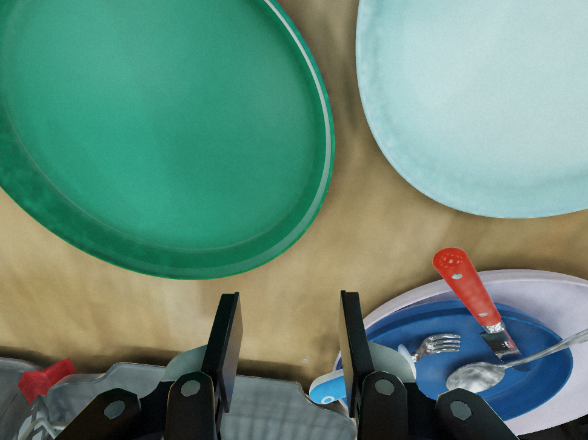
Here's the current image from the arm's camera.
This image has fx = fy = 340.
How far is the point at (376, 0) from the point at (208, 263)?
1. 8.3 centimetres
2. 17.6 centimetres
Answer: 2. 17.6 centimetres
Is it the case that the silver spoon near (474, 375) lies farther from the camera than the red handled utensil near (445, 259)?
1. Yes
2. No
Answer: 1. Yes
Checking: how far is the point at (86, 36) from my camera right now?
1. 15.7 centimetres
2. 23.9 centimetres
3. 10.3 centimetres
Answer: 1. 15.7 centimetres
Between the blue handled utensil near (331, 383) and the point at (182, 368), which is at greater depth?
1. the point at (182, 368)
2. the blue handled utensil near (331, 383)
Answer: 2. the blue handled utensil near (331, 383)
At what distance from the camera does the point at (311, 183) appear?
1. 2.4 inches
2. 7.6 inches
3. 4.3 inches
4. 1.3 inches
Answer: 2. 7.6 inches
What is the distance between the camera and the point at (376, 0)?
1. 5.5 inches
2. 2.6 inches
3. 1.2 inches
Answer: 1. 5.5 inches
